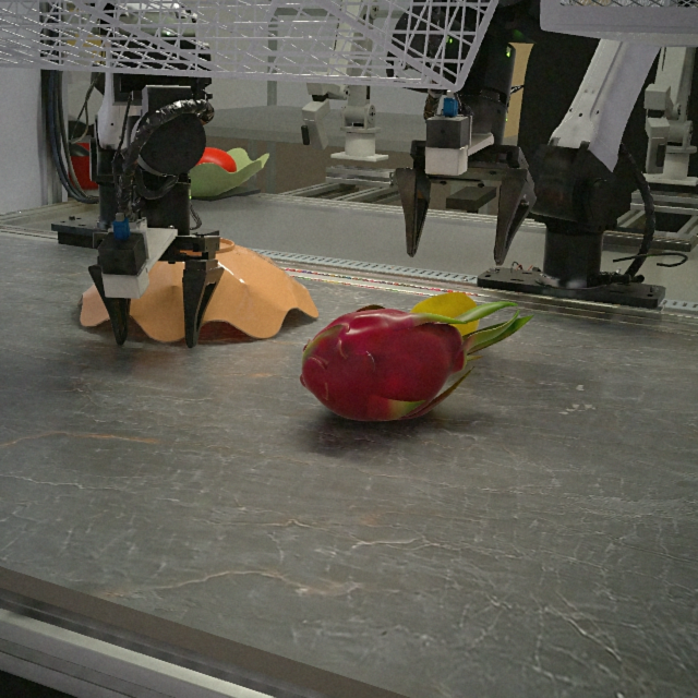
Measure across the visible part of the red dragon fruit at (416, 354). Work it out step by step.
Real span ~ 8.1 cm
Edges: (416, 313), (418, 416)
Apparent span = sqrt((418 - 416)**2 + (416 - 313)**2) = 103 px
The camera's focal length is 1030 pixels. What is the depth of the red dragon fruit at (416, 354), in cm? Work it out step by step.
Depth = focal length * real span / apparent span = 1030 * 8.1 / 103 = 81.0 cm
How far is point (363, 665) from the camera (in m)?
0.474
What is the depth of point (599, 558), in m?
0.587
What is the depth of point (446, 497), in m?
0.658
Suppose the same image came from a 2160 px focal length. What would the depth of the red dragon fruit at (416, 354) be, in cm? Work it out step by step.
Depth = focal length * real span / apparent span = 2160 * 8.1 / 103 = 169.9 cm
